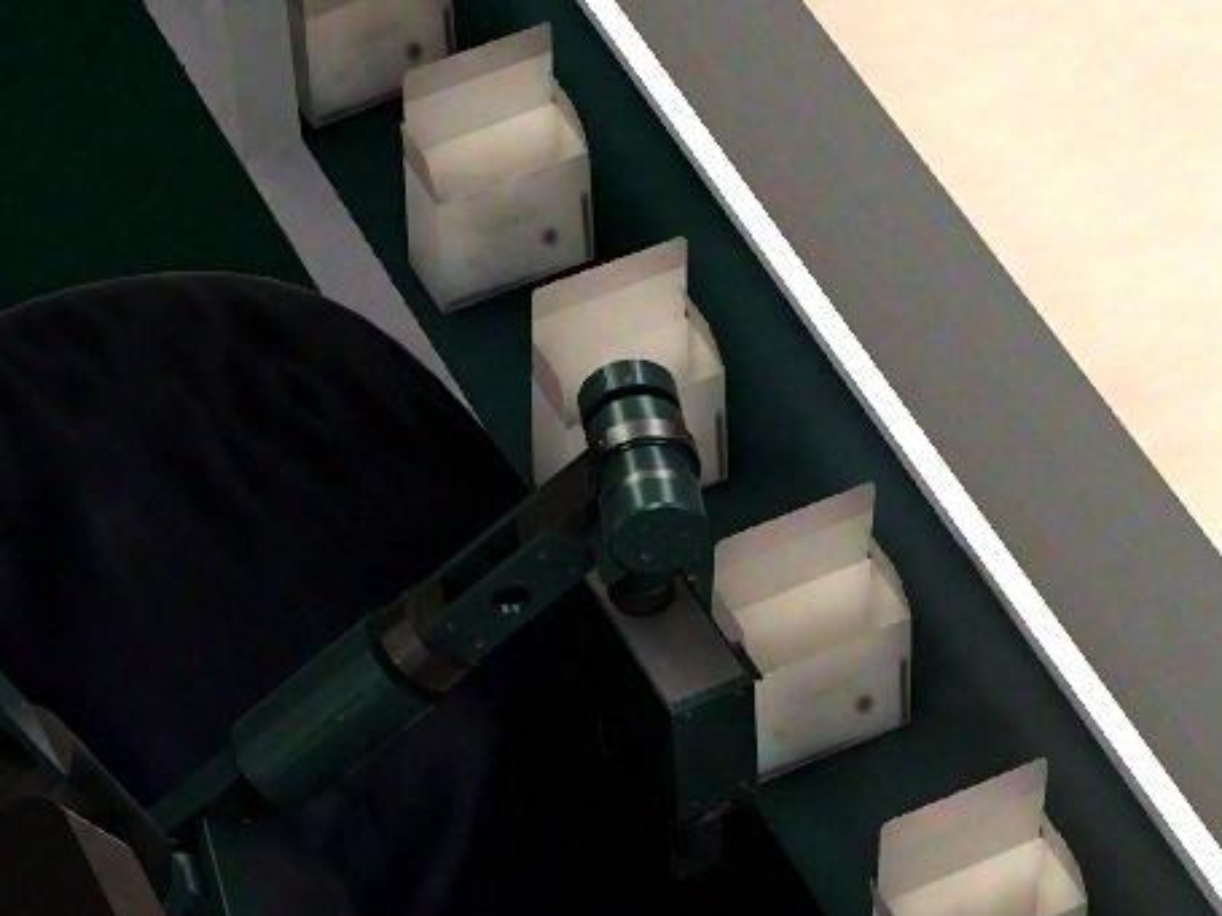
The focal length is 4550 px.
Give me the width of the white carton at pixel x=465, y=127, please. Tell me briefly.
Roughly 11 cm.

i need the depth for the white carton at pixel x=465, y=127
Answer in a sentence.
Its depth is about 275 cm.

